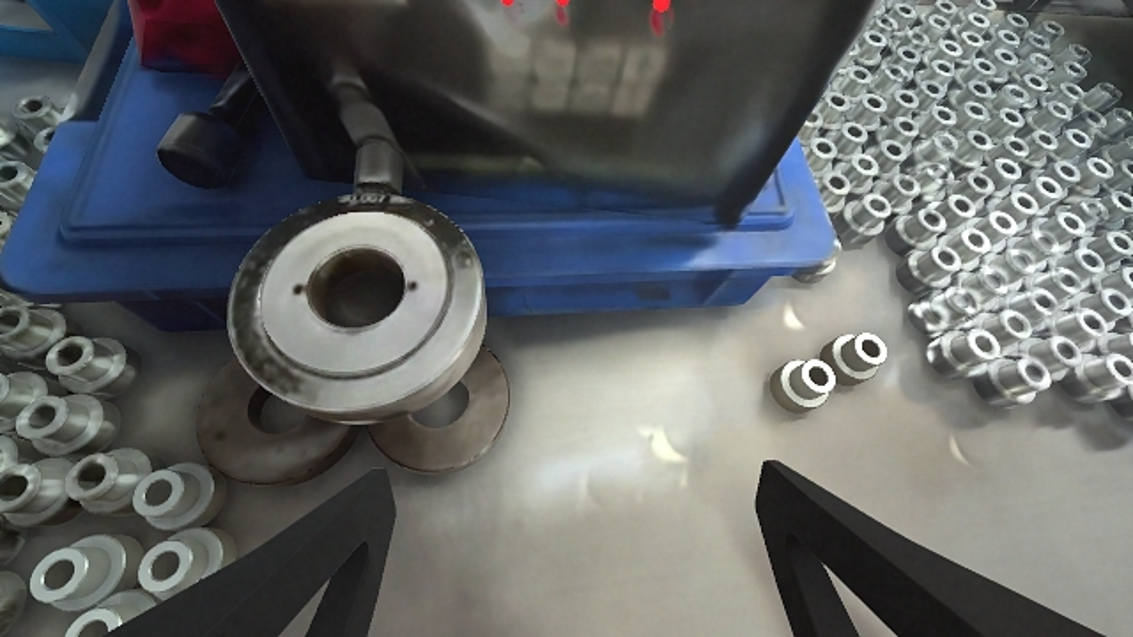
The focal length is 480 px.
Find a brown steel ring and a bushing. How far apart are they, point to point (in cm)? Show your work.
Brown steel ring: at (298, 453), depth ≈ 23.1 cm
Bushing: at (935, 308), depth ≈ 30.2 cm
Offset in the image plane ≈ 36.8 cm
Depth offset = 30.2 - 23.1 = 7.1 cm
Straight-line distance = √(offset in the image plane² + depth offset²) = √(36.8² + 7.1²) = 37.5 cm
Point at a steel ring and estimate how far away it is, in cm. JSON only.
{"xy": [354, 296], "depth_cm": 18.5}
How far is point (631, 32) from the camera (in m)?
0.154
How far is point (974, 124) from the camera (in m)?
0.374
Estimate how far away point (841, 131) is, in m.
0.349
